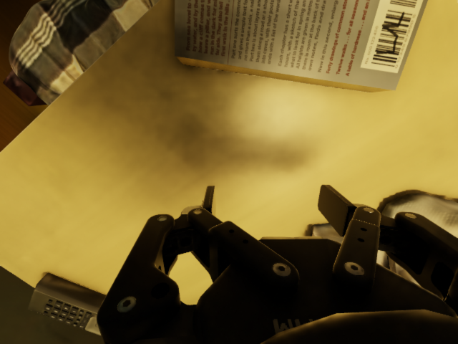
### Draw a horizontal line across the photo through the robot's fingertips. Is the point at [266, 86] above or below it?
Above

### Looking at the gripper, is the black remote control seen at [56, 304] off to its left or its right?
left

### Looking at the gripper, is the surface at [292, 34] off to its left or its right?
right

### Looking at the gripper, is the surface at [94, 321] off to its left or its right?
left

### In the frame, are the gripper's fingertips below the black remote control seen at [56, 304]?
No

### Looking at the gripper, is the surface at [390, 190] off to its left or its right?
right

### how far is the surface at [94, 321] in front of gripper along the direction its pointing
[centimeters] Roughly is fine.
3

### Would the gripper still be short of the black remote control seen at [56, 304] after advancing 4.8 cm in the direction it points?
No

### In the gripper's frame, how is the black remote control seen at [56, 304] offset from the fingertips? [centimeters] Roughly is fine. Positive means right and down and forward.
[-25, 17, 3]

